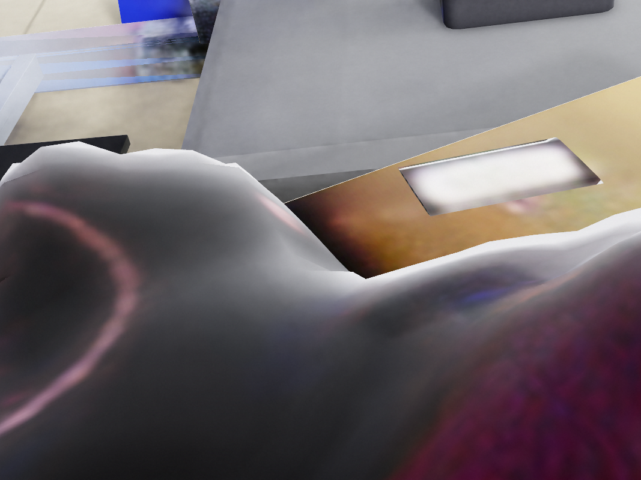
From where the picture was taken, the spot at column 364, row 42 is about 89.1 centimetres away.
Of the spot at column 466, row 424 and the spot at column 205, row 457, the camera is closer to the spot at column 466, row 424.
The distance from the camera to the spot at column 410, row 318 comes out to 30.9 centimetres.
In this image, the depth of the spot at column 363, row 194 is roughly 55.7 centimetres.
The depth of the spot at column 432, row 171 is 30.4 centimetres.
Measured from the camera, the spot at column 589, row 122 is 58.1 centimetres away.
